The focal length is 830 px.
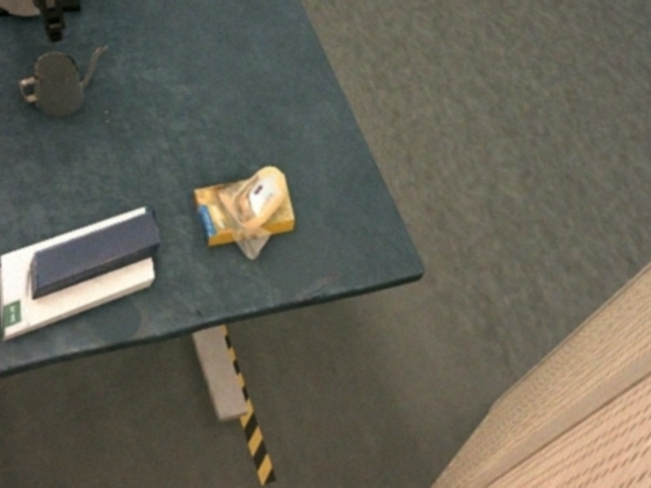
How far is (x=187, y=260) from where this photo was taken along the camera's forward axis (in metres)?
1.266

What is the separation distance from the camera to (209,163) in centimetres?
136.5

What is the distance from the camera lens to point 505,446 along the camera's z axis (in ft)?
4.397

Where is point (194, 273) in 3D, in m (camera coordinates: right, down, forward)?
(-0.199, 0.044, 1.258)

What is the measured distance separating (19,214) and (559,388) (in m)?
0.873

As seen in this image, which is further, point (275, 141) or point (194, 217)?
point (275, 141)

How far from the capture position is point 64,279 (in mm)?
1146

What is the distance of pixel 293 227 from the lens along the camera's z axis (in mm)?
1336

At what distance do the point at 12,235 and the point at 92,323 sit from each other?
188 millimetres

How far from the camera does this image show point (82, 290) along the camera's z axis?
1182 mm

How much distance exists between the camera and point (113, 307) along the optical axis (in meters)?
1.203

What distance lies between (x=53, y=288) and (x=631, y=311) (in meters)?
0.845

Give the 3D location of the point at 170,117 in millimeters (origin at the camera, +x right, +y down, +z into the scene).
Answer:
(-262, -214, 1396)

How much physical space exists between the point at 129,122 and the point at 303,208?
323 millimetres

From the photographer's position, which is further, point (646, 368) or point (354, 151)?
point (354, 151)

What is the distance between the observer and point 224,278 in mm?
1263

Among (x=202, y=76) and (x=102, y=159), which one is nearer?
(x=102, y=159)
